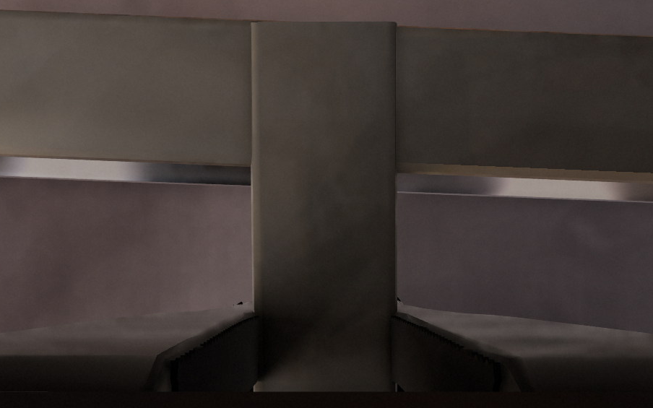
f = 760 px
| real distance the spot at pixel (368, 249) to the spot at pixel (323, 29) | 2.5 cm |
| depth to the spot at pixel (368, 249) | 8.4 cm |
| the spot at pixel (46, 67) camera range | 8.4 cm |
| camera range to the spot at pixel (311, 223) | 8.4 cm |
